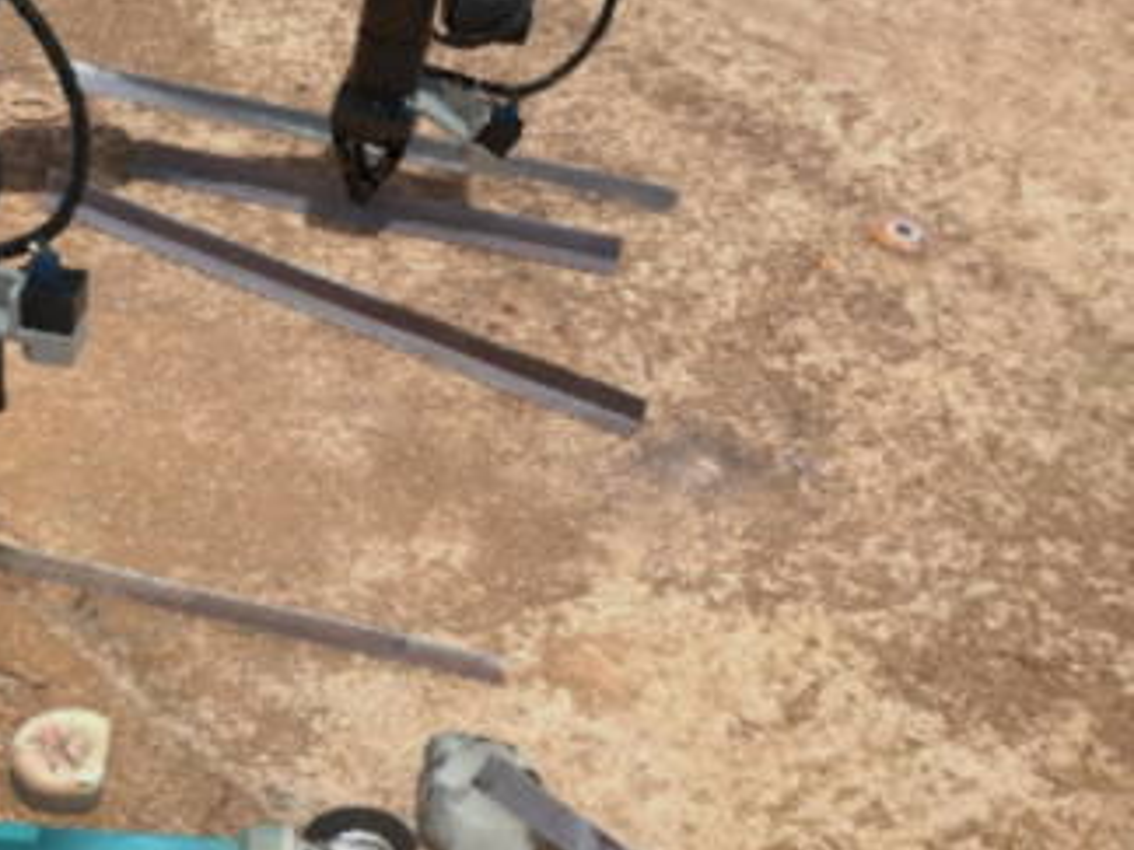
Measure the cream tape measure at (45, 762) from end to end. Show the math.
Real span: about 6.2 cm
Edges: (11, 762), (108, 762)
Apparent span = 108 - 11 = 97 px
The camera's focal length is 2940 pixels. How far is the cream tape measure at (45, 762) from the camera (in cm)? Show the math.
Depth = focal length * real span / apparent span = 2940 * 6.2 / 97 = 187.9 cm
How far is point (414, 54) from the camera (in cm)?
227.4
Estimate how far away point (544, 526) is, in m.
2.12
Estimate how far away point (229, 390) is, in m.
2.21
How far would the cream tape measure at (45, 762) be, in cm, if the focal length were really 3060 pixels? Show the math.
Depth = focal length * real span / apparent span = 3060 * 6.2 / 97 = 195.6 cm
